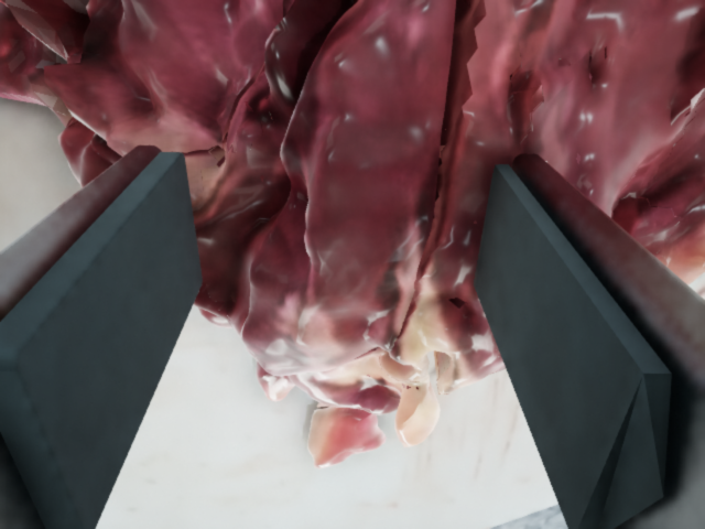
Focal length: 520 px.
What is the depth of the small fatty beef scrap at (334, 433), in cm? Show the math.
Physical size ≈ 2.7 cm
Edge pixels: (307, 444), (376, 418)
Size in pixels = √((376 − 307)² + (444 − 418)²) = 74 px
Depth = focal length × physical size / size in pixels = 520 × 2.7 / 74 = 19.0 cm
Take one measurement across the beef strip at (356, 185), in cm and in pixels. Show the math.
Physical size ≈ 2.3 cm
Edge pixels: (284, 167), (434, 205)
Size in pixels = √((434 − 284)² + (205 − 167)²) = 155 px
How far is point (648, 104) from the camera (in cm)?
8.0
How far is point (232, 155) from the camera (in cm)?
8.8
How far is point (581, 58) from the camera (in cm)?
7.5
